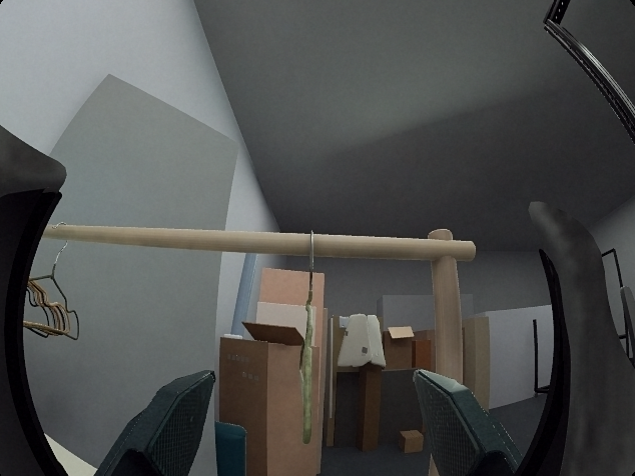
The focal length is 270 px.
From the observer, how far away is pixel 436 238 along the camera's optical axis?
0.984 feet

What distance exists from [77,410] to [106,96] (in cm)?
102.8

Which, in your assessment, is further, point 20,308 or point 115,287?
point 115,287

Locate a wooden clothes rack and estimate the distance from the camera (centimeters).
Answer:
(450, 306), 26.4 centimeters

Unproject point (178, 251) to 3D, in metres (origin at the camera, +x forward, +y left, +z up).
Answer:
(0.825, 0.462, -0.045)

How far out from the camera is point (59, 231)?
0.30 meters

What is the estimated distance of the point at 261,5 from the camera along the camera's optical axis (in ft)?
4.04

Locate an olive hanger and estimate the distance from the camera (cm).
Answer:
(306, 399), 11.8 cm

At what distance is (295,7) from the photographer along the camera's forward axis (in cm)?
125.6

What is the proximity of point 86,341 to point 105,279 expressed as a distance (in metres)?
0.19

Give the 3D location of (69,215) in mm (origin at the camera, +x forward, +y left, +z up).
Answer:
(558, 723, 67)

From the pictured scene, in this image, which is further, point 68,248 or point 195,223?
point 195,223

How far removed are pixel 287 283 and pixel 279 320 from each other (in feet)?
0.91

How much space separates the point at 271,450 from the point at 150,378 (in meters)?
0.60

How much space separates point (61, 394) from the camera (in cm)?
40.7

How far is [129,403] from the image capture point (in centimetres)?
55.1

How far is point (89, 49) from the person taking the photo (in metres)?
0.57

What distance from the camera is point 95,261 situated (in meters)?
0.60

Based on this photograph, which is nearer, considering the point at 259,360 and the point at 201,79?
the point at 259,360
